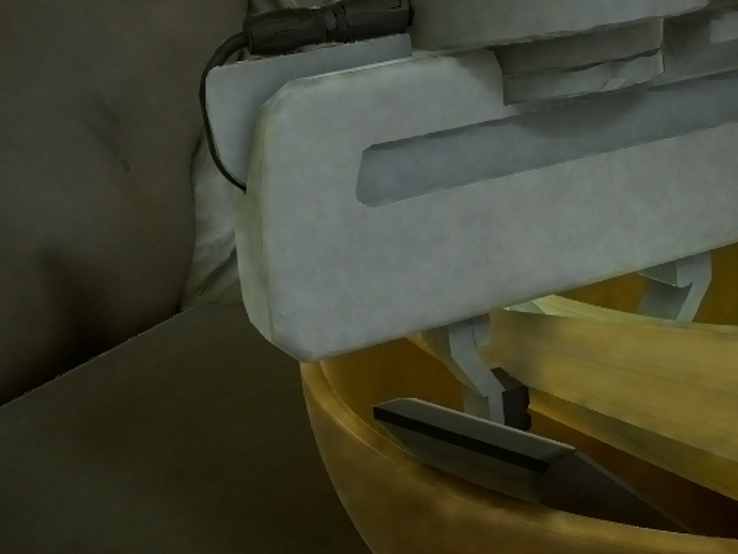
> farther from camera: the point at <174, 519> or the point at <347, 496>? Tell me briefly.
The farther one is the point at <174, 519>.
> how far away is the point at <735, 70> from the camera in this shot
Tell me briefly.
About 26.9 cm.
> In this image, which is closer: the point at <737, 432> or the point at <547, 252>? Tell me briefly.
Should be the point at <737, 432>.
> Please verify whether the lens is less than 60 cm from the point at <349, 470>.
yep
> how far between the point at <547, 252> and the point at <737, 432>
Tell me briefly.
Roughly 8.1 cm.
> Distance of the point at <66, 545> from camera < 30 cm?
nope
